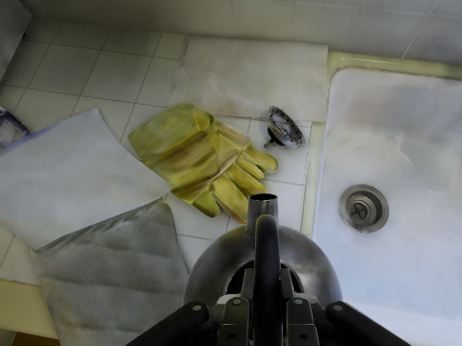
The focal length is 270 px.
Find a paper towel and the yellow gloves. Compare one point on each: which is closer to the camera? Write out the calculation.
Paper towel: at (209, 86), depth ≈ 50.2 cm
Yellow gloves: at (187, 156), depth ≈ 41.4 cm
Comparison: 41.4 < 50.2
Closer: yellow gloves
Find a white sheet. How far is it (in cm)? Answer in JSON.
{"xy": [21, 178], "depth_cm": 43.8}
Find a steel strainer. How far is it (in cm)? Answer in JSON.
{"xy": [280, 131], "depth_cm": 40.8}
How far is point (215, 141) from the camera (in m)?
0.417
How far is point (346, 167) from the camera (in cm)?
64.4
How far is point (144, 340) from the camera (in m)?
0.106
